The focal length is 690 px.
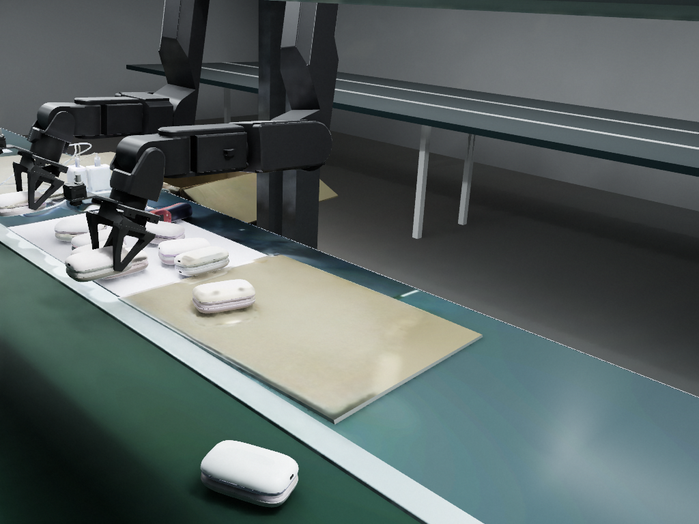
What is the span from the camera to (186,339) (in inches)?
39.83

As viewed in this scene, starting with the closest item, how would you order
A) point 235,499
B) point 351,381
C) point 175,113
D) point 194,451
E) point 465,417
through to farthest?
point 235,499, point 194,451, point 465,417, point 351,381, point 175,113

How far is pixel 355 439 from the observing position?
31.53 inches

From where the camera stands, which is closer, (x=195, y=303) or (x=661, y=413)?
(x=661, y=413)

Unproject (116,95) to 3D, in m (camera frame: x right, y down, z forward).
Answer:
(-0.513, -0.366, 1.527)

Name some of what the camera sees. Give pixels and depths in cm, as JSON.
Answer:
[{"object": "white rounded block", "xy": [104, 273], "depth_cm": 107.3}, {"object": "cardboard sheet", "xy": [289, 349], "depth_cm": 99.1}]

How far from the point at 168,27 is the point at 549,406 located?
116.1 cm

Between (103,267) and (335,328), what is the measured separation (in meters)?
0.369

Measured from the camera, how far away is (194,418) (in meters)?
0.832

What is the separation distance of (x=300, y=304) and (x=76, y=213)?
709 mm

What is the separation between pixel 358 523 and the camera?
2.220 ft

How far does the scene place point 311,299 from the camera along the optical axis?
3.821ft

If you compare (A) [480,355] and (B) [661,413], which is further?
(A) [480,355]

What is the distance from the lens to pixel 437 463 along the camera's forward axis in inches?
30.16

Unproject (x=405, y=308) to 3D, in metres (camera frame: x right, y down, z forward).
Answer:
(0.092, 0.077, 1.147)

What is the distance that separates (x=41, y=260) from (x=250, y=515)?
0.800 meters

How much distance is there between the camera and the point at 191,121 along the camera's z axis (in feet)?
5.315

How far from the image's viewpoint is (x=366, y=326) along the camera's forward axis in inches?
42.39
